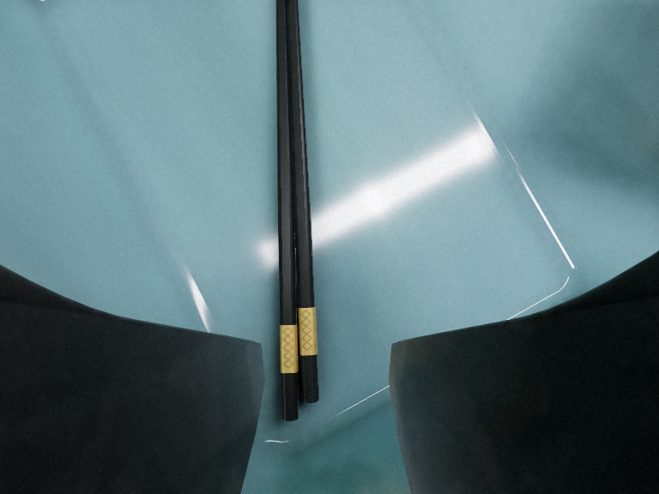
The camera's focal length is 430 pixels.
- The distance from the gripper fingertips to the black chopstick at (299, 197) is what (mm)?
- 104mm
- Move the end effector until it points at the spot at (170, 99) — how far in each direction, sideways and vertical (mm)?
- Left by 73mm, up by 36mm
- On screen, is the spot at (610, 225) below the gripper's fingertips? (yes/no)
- No
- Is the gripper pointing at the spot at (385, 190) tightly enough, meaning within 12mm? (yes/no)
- No
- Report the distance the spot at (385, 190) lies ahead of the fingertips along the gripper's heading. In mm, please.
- 113mm
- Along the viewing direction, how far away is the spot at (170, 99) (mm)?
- 199mm
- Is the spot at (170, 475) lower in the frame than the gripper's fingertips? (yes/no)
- Yes
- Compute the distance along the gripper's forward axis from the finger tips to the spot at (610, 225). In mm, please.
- 80mm
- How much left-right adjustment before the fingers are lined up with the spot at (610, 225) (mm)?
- Right by 111mm
